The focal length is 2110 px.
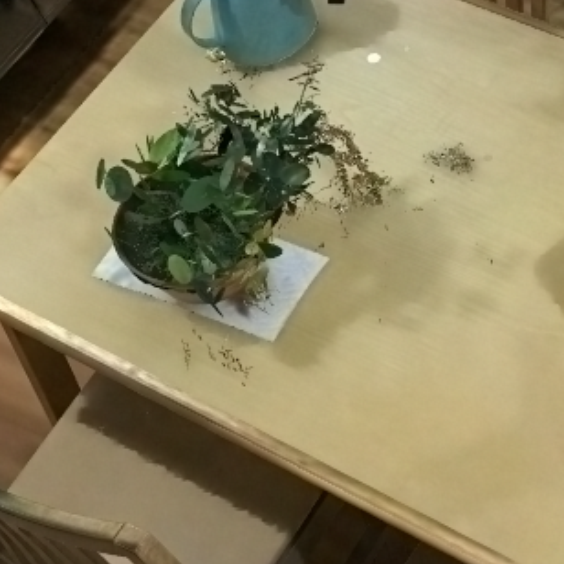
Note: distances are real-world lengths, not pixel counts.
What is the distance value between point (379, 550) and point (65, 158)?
0.785 meters

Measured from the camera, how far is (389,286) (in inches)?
105.59

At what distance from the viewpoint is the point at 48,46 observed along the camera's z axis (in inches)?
161.05

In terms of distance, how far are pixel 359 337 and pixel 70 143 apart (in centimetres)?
54.9

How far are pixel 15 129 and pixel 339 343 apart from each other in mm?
1496

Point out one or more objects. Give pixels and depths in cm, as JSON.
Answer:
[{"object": "plant", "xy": [209, 229], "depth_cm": 258.3}]

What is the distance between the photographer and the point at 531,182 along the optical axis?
2.739 meters

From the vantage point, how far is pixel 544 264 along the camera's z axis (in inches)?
104.65

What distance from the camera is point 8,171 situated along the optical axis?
12.851 feet

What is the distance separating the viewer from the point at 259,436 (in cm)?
258.5

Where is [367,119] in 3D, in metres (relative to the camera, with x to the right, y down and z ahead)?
(0.115, -0.219, 2.854)

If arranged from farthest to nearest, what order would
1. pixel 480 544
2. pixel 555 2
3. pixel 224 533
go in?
pixel 555 2 → pixel 224 533 → pixel 480 544

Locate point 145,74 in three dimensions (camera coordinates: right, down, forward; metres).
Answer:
(-0.193, -0.293, 2.980)

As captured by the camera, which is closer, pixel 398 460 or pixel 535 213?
pixel 398 460

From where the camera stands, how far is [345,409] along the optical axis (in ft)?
8.480

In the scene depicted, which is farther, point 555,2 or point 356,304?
point 555,2

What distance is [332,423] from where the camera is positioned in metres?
2.576

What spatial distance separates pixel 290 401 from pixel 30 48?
1.683 metres
